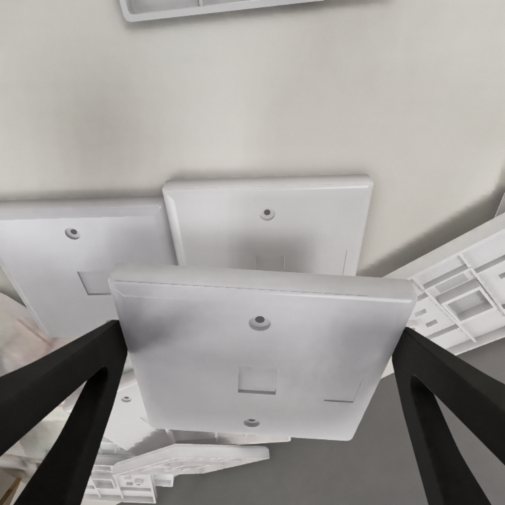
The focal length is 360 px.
Up-down offset from the TCP line to the faceplate at pixel 200,461, per the wrist camera? I need it in inches.
7.7 inches down.
Where is the faceplate at pixel 200,461 left-right relative to the gripper fingers, and how far? I need it in inches.
1.8 inches to the left.
